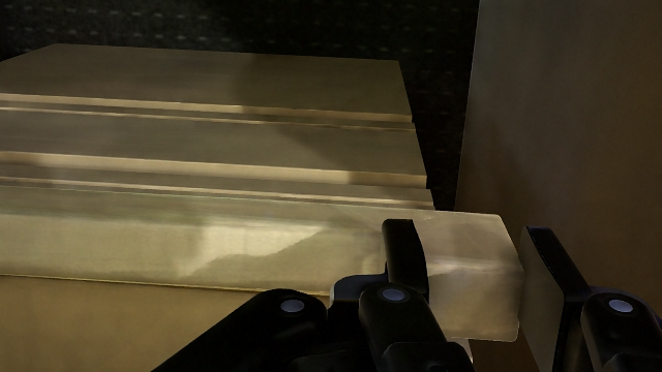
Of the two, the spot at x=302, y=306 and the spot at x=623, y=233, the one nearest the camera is the spot at x=302, y=306.
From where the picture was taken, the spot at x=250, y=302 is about 121 mm away.
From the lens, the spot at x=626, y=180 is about 322 mm away.
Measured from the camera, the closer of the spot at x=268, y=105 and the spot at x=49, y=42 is the spot at x=268, y=105.
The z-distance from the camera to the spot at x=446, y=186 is 899 mm.
